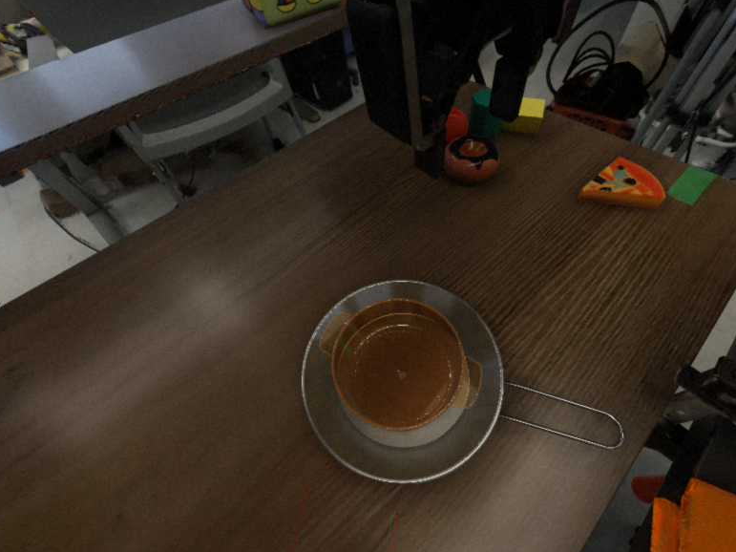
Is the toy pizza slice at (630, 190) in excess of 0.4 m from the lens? no
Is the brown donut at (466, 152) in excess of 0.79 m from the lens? no
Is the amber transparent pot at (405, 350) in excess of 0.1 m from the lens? yes
